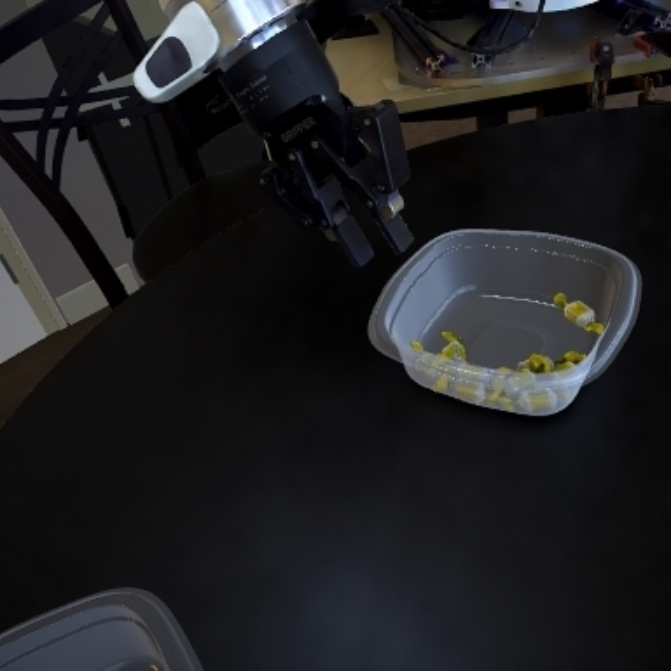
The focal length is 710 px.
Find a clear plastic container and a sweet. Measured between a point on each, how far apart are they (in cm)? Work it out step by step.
Clear plastic container: pixel (425, 303), depth ≈ 56.8 cm
Sweet: pixel (575, 311), depth ≈ 54.0 cm
Difference in the image plane ≈ 11.1 cm
Depth difference = 56.8 − 54.0 = 2.8 cm
Straight-line distance = √(difference in the image plane² + depth difference²) = √(11.1² + 2.8²) = 11.4 cm
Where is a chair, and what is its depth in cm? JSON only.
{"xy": [180, 224], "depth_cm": 137.7}
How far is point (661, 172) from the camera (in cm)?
68.3
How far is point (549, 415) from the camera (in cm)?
48.8
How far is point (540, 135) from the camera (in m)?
0.785
